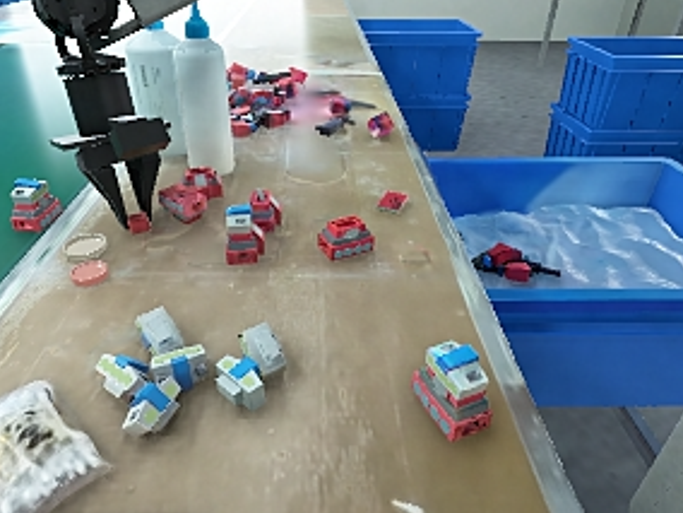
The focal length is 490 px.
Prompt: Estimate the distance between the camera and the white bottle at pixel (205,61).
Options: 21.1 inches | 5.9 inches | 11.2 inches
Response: 21.1 inches

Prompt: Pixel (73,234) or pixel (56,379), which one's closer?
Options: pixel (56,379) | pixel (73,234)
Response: pixel (56,379)

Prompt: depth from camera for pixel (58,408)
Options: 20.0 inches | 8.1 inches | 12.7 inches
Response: 12.7 inches

